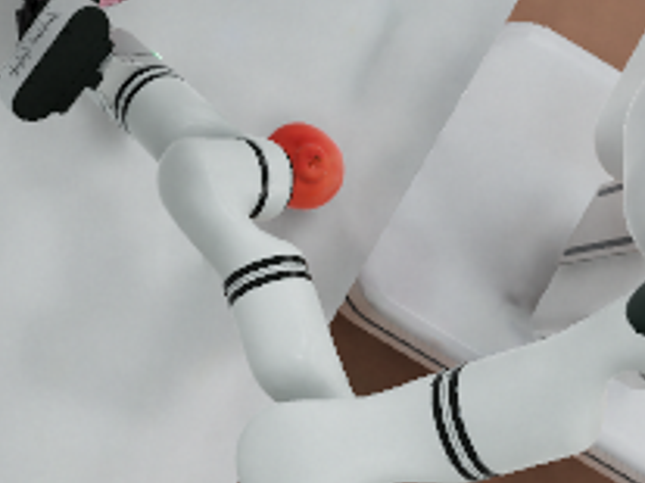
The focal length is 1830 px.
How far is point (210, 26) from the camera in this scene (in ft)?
5.358

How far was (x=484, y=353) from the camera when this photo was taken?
6.863 feet

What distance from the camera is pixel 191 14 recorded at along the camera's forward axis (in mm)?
1631

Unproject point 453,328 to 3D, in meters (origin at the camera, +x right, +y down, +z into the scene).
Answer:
(0.145, 0.097, 2.088)

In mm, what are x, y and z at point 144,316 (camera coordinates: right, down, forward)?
(-156, 66, 1607)

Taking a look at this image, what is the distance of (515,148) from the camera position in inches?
83.18

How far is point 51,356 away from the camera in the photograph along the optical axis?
159.2 centimetres

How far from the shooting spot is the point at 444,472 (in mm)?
1130

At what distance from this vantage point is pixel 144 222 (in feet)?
5.290

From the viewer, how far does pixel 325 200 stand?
1.593 meters

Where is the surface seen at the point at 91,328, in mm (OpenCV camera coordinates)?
(-202, 77, 1599)

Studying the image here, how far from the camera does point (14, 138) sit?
1599mm
